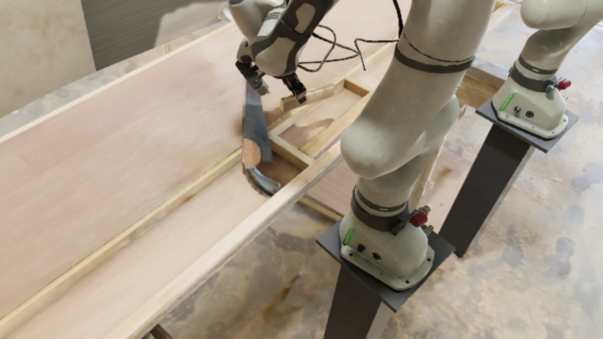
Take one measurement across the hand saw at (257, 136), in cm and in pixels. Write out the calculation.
Actual size ≈ 7.7 cm
Endpoints: (242, 140), (268, 134)
Size in the image = √((268 − 242)² + (140 − 134)²) = 27 px
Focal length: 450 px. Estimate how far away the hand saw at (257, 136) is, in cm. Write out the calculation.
Depth = focal length × actual size ÷ size in the image = 450 × 7.7 ÷ 27 = 128.3 cm
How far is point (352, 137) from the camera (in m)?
0.731
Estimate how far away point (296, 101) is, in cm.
119.7
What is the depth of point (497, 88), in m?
1.601
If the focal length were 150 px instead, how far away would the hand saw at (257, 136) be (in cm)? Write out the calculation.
Depth = focal length × actual size ÷ size in the image = 150 × 7.7 ÷ 27 = 42.8 cm
